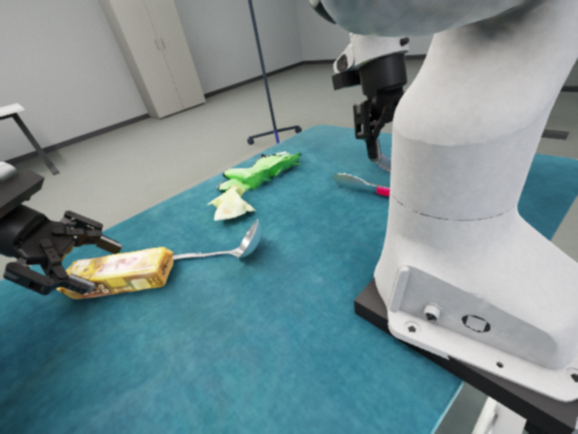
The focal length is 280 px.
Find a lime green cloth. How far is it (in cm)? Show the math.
Pixel: (267, 168)
Endpoints: (216, 189), (301, 152)
Size in the image = sqrt((301 - 216)^2 + (189 - 152)^2) = 93 px
Physical size ≈ 24.1 cm
Distance = focal length * physical size / size in the image = 280 * 24.1 / 93 = 72.6 cm
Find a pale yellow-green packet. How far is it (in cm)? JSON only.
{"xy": [228, 204], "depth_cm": 57.9}
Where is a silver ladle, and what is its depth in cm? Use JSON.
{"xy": [246, 250], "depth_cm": 45.7}
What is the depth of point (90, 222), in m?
0.49
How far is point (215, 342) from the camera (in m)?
0.37
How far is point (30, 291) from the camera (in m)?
0.52
